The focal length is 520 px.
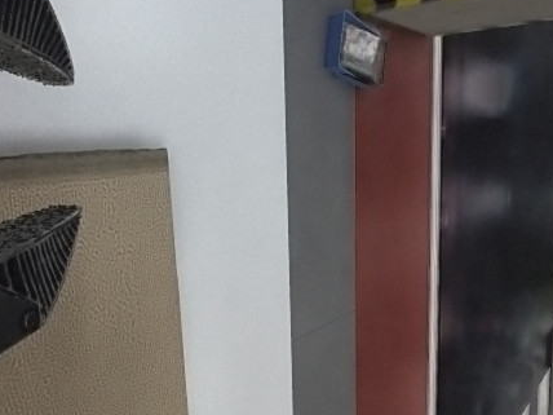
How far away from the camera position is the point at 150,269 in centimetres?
32.0

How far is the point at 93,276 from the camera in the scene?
289mm

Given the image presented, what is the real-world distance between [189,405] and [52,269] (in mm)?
249

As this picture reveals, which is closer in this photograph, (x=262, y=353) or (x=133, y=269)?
(x=133, y=269)

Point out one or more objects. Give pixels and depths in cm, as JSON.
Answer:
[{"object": "rectangular container", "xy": [379, 78], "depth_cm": 197.2}, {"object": "crumpled whitish package", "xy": [362, 43], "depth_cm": 191.4}, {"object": "blue bin", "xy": [337, 27], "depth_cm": 186.2}]

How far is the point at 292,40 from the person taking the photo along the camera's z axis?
1.739 meters

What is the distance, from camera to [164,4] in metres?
0.337

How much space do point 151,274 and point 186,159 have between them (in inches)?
3.38

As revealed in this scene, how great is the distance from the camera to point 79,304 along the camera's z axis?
0.284 meters

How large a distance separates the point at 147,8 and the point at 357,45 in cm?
169.0

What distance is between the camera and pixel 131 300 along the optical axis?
1.017 feet

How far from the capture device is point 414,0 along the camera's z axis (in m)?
1.905

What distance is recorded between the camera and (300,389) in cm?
190.3

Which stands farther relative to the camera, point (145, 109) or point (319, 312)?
point (319, 312)

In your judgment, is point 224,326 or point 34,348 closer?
point 34,348

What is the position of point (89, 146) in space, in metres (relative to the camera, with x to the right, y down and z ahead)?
(-0.109, -0.036, 0.303)

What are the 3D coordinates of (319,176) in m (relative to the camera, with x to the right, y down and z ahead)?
(0.161, -0.115, 1.918)

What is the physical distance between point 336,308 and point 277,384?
1.645m
